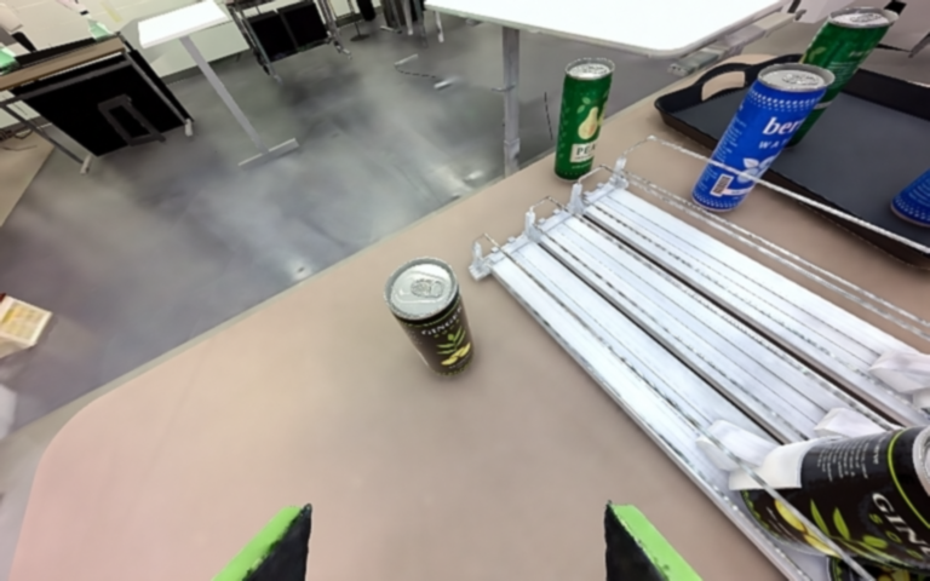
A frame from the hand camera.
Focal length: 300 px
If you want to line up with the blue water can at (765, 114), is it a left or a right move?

Right

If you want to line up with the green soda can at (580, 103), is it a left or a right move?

Right

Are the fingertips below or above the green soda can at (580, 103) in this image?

Below

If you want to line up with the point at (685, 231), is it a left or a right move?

Right

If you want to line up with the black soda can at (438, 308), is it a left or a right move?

Left

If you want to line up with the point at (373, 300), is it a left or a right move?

Left

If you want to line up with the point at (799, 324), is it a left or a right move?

Right

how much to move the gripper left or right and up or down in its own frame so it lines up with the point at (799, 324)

Right: 0.293 m, up: 0.069 m

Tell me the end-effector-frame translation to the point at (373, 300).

Left: 0.107 m, up: 0.099 m, forward: 0.246 m

